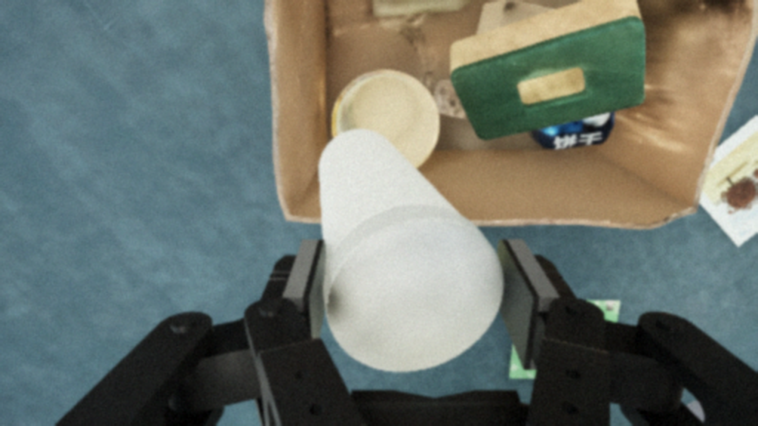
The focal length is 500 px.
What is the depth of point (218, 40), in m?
0.397
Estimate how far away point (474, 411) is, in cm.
8.8
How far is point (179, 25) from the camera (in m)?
0.394
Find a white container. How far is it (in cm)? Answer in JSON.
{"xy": [385, 182], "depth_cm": 16.7}
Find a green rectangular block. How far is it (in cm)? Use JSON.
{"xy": [504, 64], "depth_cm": 30.1}
